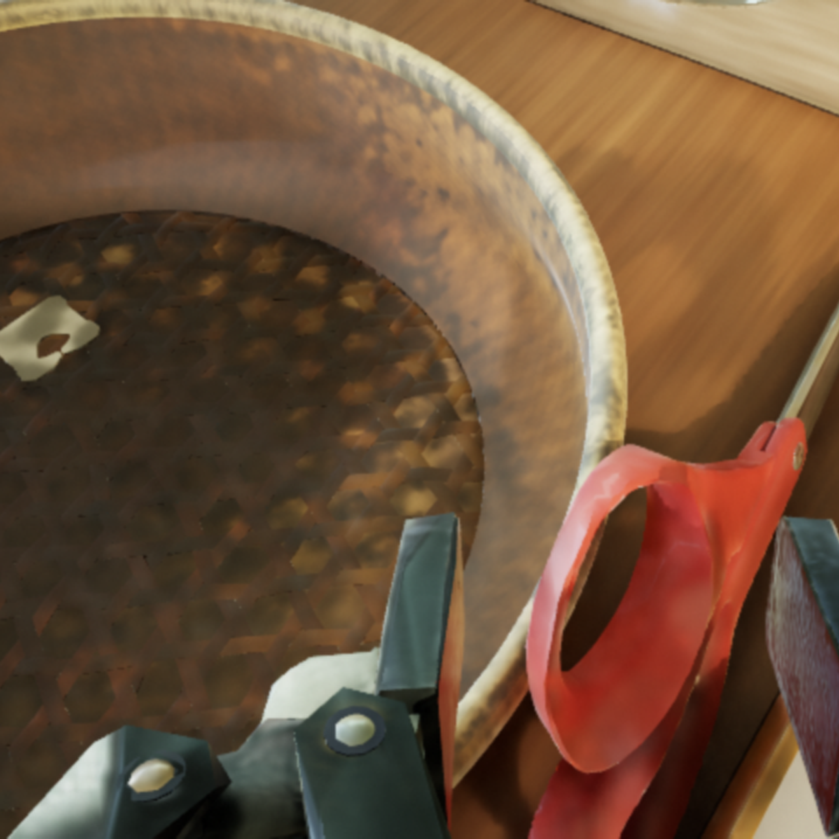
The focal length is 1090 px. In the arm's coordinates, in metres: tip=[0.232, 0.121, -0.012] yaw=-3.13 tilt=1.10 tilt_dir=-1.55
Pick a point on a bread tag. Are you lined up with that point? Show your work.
Bread tag: pixel (37, 320)
Spot straight below the gripper: (602, 673)
Error right in the image ~ -0.143 m
Error up in the image ~ 0.117 m
Image right, in the arm's axes = (cos(yaw), sin(yaw)) = (cos(-3.13), sin(-3.13)) = (-1.000, -0.012)
Image up, in the arm's axes = (-sin(yaw), cos(yaw)) = (0.012, -1.000)
Move = error right * image right + error up * image up = -0.143 * (-1.000, -0.012) + 0.117 * (0.012, -1.000) = (0.144, -0.115) m
Goal = tip + move = (0.232, 0.121) + (0.144, -0.115) = (0.376, 0.006) m
Distance to move = sqrt(0.144**2 + (-0.115)**2) = 0.184 m
Lined up (within 0.02 m)? 0.184 >= 0.02, so no
